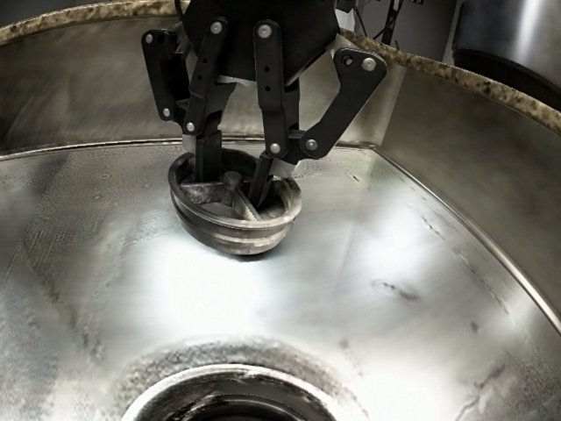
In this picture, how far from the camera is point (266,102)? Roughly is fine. 11 cm
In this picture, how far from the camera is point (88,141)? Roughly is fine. 21 cm
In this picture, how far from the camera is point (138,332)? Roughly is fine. 9 cm
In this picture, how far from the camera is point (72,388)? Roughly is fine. 6 cm
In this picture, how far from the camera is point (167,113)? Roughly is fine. 13 cm
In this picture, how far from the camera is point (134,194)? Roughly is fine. 17 cm
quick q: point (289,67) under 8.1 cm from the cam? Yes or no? no
